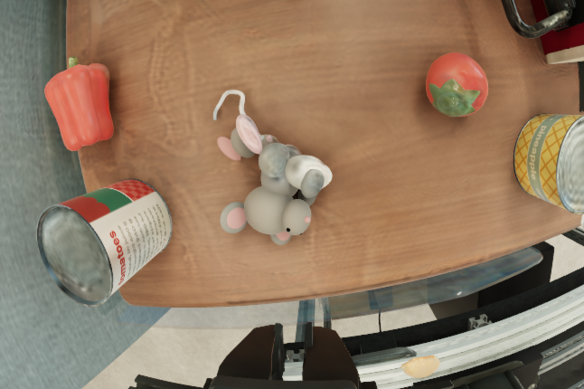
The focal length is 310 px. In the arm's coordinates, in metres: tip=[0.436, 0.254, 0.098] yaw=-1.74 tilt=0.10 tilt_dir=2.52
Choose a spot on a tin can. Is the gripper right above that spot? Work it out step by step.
Tin can: pixel (573, 157)
Going straight down, the gripper lands at: (305, 245)
Offset right in the image ≈ 0.171 m
Offset up in the image ≈ 0.068 m
Image right, in the arm's axes = (cos(yaw), sin(yaw)) = (cos(-1.74), sin(-1.74)) = (-0.168, -0.986)
Image up, in the arm's axes = (-sin(yaw), cos(yaw)) = (0.986, -0.168)
Move = offset right × image right + offset up × image up = 0.171 × (-0.168, -0.986) + 0.068 × (0.986, -0.168) = (0.038, -0.180) m
Target = tip + move = (0.436, 0.254) + (0.038, -0.180) = (0.474, 0.074) m
Distance to move = √(0.038² + (-0.180)²) = 0.184 m
Lined up (within 0.02 m)? 0.184 ≥ 0.02, so no
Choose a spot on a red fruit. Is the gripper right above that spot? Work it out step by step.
Red fruit: pixel (451, 96)
Going straight down, the gripper lands at: (305, 245)
Offset right in the image ≈ 0.085 m
Offset up in the image ≈ 0.101 m
Image right, in the arm's axes = (cos(yaw), sin(yaw)) = (cos(-1.74), sin(-1.74)) = (-0.168, -0.986)
Image up, in the arm's axes = (-sin(yaw), cos(yaw)) = (0.986, -0.168)
Move = offset right × image right + offset up × image up = 0.085 × (-0.168, -0.986) + 0.101 × (0.986, -0.168) = (0.085, -0.101) m
Target = tip + move = (0.436, 0.254) + (0.085, -0.101) = (0.521, 0.153) m
Distance to move = √(0.085² + (-0.101)²) = 0.132 m
Lined up (within 0.02 m)? 0.132 ≥ 0.02, so no
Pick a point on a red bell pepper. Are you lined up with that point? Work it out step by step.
Red bell pepper: pixel (82, 89)
Going straight down, the gripper lands at: (305, 245)
Offset right in the image ≈ -0.147 m
Offset up in the image ≈ 0.111 m
Image right, in the arm's axes = (cos(yaw), sin(yaw)) = (cos(-1.74), sin(-1.74)) = (-0.168, -0.986)
Image up, in the arm's axes = (-sin(yaw), cos(yaw)) = (0.986, -0.168)
Move = offset right × image right + offset up × image up = -0.147 × (-0.168, -0.986) + 0.111 × (0.986, -0.168) = (0.134, 0.126) m
Target = tip + move = (0.436, 0.254) + (0.134, 0.126) = (0.570, 0.380) m
Distance to move = √(0.134² + 0.126²) = 0.184 m
Lined up (within 0.02 m)? 0.184 ≥ 0.02, so no
